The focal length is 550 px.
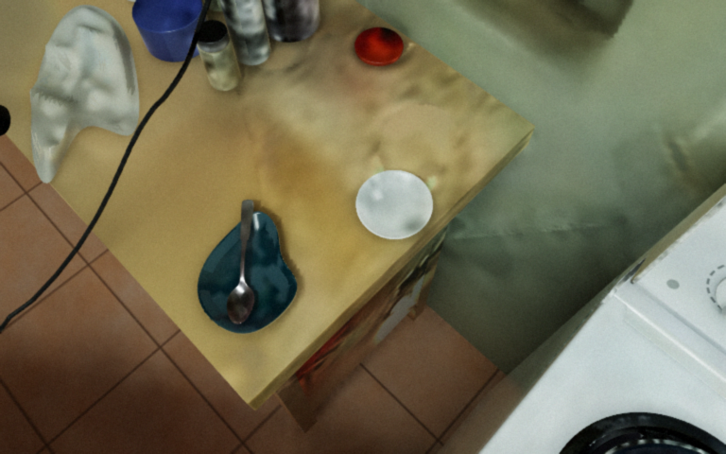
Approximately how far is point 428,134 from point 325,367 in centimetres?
56.3

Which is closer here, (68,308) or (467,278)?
(467,278)

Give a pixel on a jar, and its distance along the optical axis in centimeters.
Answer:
[215, 43], 71.8 centimeters

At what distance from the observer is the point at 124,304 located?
1604 millimetres

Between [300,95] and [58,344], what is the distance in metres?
1.190

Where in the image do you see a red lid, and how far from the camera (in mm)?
(371, 48), 823 mm

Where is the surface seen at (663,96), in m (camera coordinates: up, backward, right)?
(0.140, -0.595, 0.322)

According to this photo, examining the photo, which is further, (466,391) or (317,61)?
(466,391)

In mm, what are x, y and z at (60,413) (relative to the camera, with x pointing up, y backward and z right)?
(-493, -1466, -798)

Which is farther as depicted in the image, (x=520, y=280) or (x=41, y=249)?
(x=41, y=249)

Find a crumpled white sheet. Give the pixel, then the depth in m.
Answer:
[88,48], 0.802 m

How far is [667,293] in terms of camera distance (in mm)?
514

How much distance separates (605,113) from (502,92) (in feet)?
0.505

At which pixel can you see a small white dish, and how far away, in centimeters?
[405,194], 71.5 centimeters

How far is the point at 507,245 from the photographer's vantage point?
104.5 cm

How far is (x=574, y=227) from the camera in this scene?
2.818ft

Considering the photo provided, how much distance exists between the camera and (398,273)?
107.3 centimetres

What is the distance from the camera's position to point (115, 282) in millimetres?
1634

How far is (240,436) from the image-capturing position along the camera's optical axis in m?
1.440

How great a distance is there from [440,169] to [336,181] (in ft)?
0.456

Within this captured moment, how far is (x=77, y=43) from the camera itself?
805 millimetres

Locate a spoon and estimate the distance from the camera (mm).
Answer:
(239,307), 638 mm
